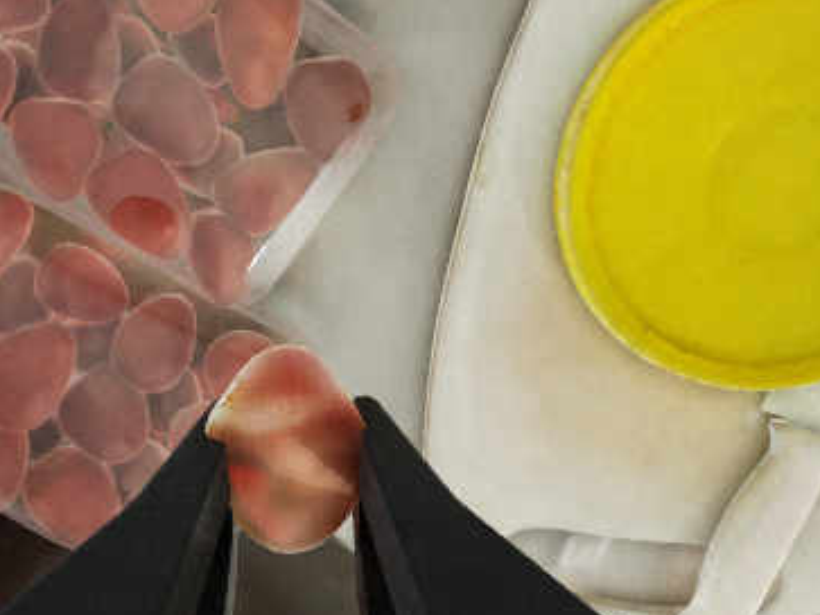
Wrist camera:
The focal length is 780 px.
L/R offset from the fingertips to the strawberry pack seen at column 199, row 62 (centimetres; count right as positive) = -3.0
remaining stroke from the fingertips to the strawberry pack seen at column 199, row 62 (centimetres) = 15.9
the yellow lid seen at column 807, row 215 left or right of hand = right
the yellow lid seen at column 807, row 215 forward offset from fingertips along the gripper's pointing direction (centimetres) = 17.7
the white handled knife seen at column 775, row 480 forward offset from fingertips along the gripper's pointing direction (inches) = 5.5
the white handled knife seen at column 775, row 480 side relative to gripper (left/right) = right
